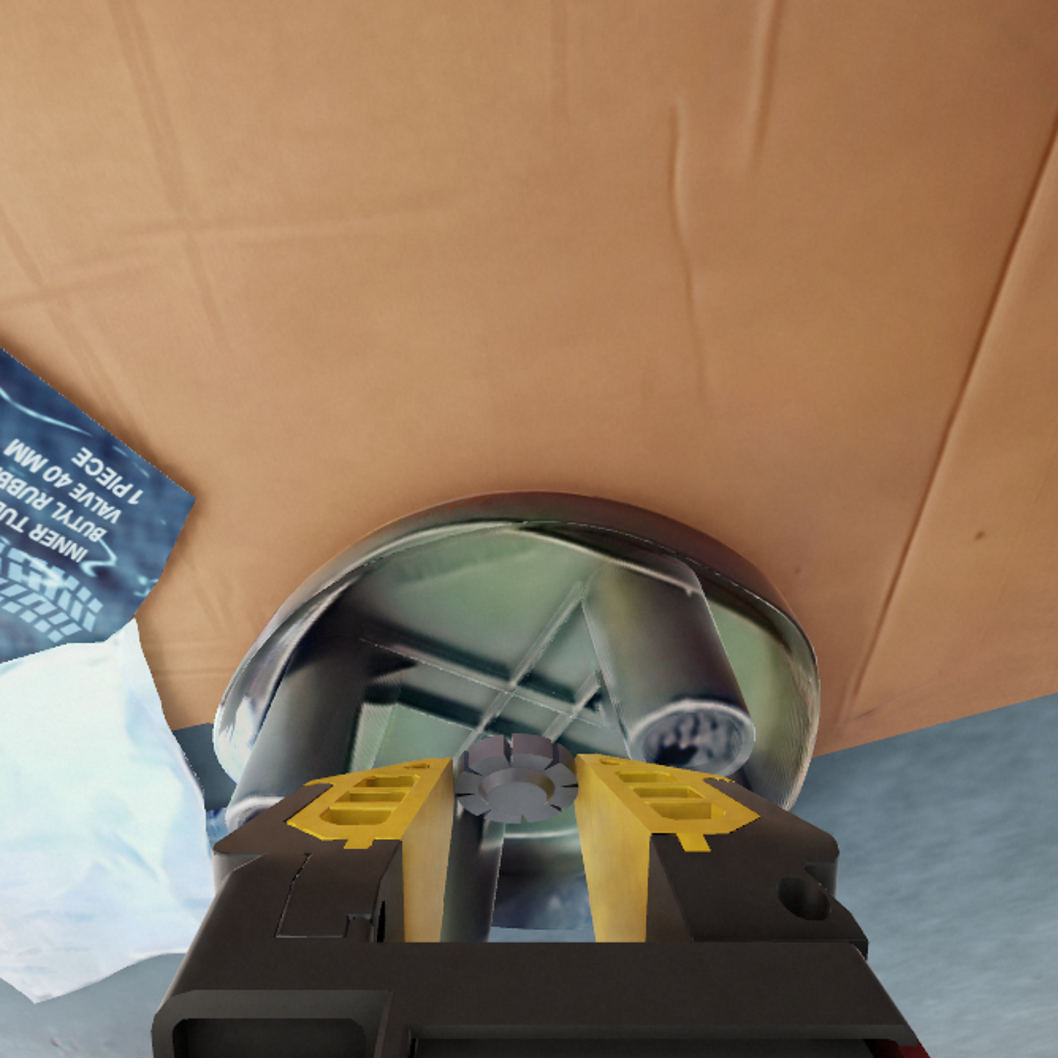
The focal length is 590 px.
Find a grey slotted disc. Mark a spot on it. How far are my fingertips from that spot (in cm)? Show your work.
Where the fingertips would meet: at (516, 784), depth ≈ 14.2 cm
Grey slotted disc: at (525, 775), depth ≈ 13.3 cm
Forward = object depth - fingertip depth = 13.3 - 14.2 = -0.9 cm
Right of the fingertips ≈ 0.2 cm
Down from the fingertips ≈ -0.7 cm
Straight-line distance = sqrt(forward^2 + right^2 + down^2) = sqrt((-0.9)^2 + 0.2^2 + (-0.7)^2) = 1.2 cm
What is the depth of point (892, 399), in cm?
27.2
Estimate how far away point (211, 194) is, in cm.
21.9
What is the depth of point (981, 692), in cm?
38.0
